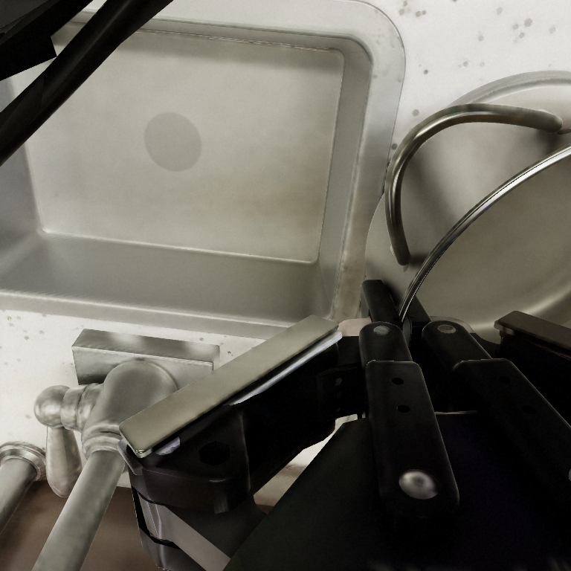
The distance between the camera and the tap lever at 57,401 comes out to 27.3 centimeters.
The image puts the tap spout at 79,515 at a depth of 21.6 centimeters.
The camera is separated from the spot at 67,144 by 31.0 centimeters.
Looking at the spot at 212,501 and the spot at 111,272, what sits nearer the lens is the spot at 212,501.
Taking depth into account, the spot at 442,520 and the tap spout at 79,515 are 20.4 centimeters apart.
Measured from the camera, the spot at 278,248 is 33.7 centimeters away.
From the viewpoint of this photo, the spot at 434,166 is 15.0 centimeters away.
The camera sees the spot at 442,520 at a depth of 6.6 centimeters.
